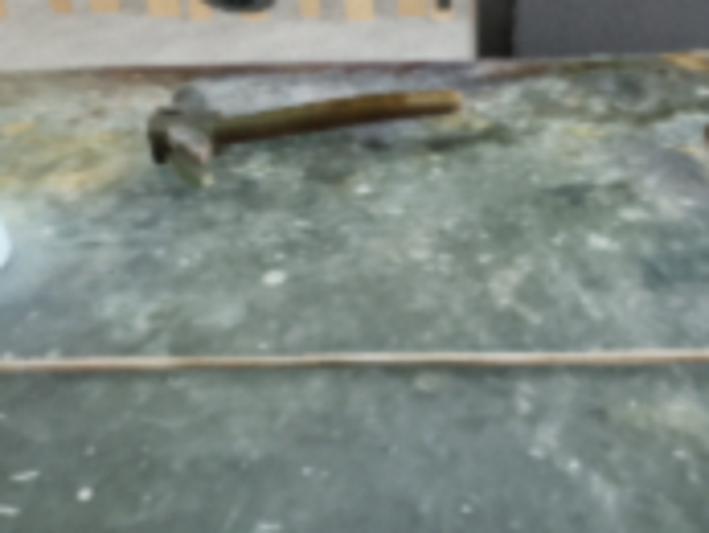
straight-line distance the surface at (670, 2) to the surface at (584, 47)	3.5 inches
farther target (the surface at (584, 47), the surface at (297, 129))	the surface at (584, 47)
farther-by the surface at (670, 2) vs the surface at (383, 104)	7.4 inches
